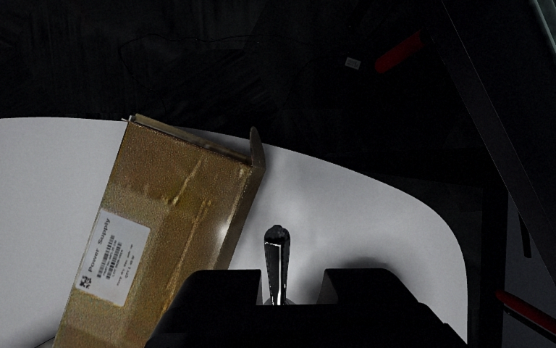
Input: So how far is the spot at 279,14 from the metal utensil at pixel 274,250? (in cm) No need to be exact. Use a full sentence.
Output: From the spot at 279,14 to the metal utensil at pixel 274,250 it is 120 centimeters.
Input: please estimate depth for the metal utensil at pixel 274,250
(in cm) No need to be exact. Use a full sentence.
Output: The camera depth at the metal utensil at pixel 274,250 is 13 centimeters.
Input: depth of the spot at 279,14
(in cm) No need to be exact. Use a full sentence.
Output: From where the picture was taken, the spot at 279,14 is about 93 centimeters away.
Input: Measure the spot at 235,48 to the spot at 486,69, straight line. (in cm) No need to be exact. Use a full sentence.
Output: The 3D distance between the spot at 235,48 and the spot at 486,69 comes to 106 centimeters.
